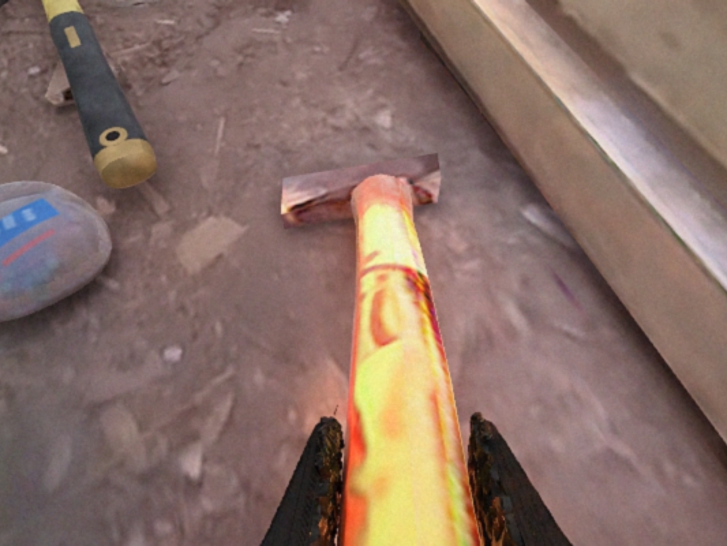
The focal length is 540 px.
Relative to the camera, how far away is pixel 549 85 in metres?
0.21

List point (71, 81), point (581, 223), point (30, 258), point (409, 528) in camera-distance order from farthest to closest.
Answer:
point (71, 81), point (30, 258), point (581, 223), point (409, 528)

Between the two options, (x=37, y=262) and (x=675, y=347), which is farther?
(x=37, y=262)

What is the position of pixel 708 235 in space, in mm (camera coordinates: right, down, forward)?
(113, -12, 173)

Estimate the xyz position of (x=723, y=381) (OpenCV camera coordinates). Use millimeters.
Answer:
(118, 36, 174)

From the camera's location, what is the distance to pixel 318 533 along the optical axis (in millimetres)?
86

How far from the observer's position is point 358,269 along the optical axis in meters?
0.20

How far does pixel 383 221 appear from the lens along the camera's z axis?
21.0 cm

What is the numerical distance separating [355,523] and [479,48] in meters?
0.22

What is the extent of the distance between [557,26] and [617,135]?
0.06 meters

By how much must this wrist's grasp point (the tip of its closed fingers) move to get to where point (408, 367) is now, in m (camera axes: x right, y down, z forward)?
(0.003, -0.012, 0.016)

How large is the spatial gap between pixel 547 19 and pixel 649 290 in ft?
0.40

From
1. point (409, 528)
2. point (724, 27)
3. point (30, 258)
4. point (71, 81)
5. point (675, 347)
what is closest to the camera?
point (409, 528)

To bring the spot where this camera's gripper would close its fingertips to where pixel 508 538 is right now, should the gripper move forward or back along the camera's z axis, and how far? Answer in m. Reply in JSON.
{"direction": "back", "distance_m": 0.032}

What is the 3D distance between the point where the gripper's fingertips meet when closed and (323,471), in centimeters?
2.7

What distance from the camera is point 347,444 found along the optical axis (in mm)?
129

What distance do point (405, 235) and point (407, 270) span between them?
2.6cm

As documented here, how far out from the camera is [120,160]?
283mm

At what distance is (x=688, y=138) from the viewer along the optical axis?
181 millimetres

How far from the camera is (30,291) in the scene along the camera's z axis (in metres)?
0.26

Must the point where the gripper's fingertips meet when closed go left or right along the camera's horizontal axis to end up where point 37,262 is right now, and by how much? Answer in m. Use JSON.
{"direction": "left", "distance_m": 0.167}

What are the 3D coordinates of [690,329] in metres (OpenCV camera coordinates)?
(0.111, 0.019, 0.180)

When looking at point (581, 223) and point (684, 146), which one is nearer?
point (684, 146)

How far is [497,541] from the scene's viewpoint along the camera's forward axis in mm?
93

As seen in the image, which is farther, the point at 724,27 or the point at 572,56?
the point at 572,56

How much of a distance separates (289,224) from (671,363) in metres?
0.18
